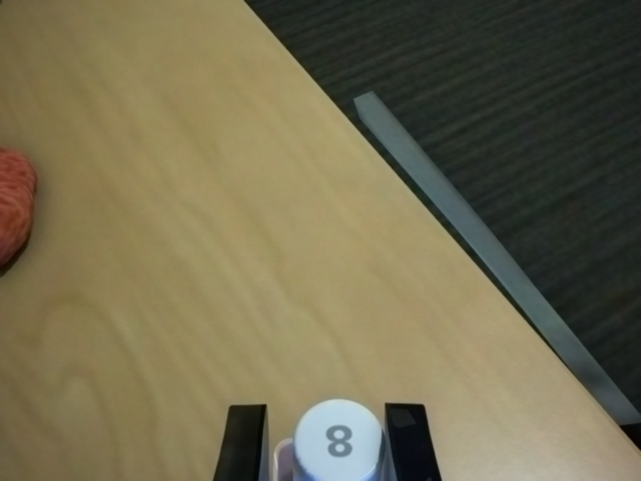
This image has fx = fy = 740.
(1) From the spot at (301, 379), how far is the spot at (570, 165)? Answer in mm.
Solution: ~1130 mm.
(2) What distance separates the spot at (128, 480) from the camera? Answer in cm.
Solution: ~19.9 cm.
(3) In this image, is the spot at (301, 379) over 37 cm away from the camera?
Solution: No.
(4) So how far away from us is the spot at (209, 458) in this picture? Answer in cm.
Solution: ~20.3 cm.
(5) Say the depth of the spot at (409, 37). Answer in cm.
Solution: ~142.9 cm.
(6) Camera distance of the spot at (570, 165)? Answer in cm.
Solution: ~124.9 cm.
